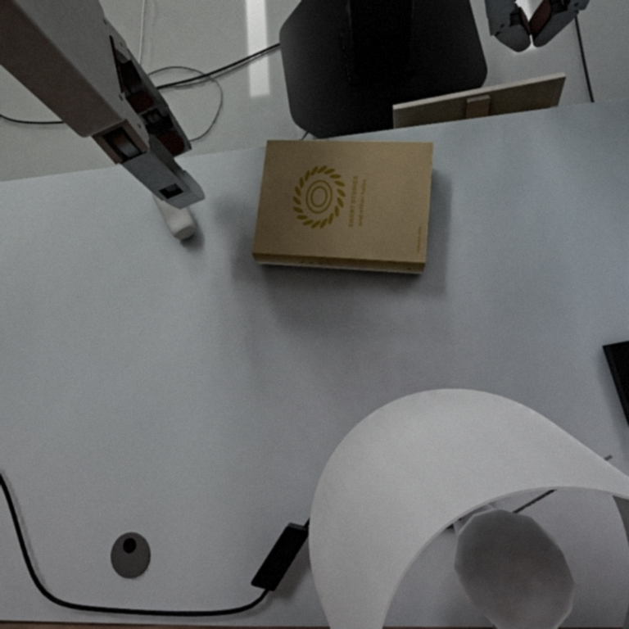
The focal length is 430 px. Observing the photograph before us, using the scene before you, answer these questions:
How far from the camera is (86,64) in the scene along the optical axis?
32.2 cm

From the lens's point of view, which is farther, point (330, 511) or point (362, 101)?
point (362, 101)

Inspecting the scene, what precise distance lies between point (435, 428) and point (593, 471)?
84mm

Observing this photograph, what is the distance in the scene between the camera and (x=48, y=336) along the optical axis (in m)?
0.609

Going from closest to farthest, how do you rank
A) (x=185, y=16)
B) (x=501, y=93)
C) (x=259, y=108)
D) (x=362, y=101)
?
(x=501, y=93) → (x=362, y=101) → (x=259, y=108) → (x=185, y=16)

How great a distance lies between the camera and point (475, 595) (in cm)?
22.1

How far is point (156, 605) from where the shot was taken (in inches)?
20.47

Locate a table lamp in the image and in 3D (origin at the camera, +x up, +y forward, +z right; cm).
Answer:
[507, 568], at (-12.4, 20.9, 9.4)

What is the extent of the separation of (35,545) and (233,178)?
1.824ft

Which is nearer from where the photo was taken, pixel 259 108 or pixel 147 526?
pixel 147 526

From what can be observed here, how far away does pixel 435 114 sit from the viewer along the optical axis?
0.814 meters

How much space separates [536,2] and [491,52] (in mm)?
226

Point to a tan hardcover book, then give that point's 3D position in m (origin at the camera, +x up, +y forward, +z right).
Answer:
[329, 187], at (0.160, 0.538, 0.019)

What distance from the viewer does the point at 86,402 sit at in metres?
0.582

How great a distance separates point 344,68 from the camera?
1158mm

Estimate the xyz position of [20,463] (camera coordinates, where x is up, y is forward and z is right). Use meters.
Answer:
(-0.202, 0.581, -0.399)

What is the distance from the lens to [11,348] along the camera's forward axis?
0.615 metres

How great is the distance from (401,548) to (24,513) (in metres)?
0.604

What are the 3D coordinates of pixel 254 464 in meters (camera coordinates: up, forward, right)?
(-0.187, 0.533, -0.075)
